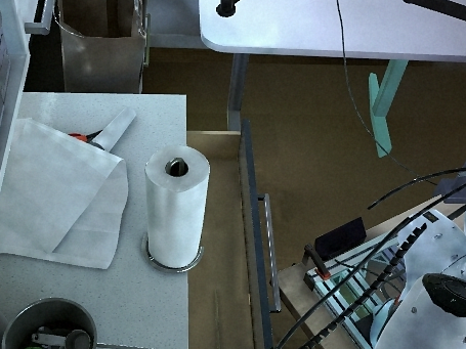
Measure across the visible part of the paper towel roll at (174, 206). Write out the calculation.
Physical size: about 11.5 cm
Endpoints: (146, 206), (204, 206)
Size in the image = 204 - 146 = 58 px
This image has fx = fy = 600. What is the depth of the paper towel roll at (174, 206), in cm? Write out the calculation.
Distance from the camera = focal length * physical size / size in the image = 600 * 11.5 / 58 = 119.0 cm
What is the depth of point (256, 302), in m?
1.39
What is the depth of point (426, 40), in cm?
210.8
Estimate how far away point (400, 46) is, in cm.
208.3
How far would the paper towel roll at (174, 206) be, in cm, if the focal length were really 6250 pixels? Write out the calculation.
Distance from the camera = focal length * physical size / size in the image = 6250 * 11.5 / 58 = 1239.2 cm
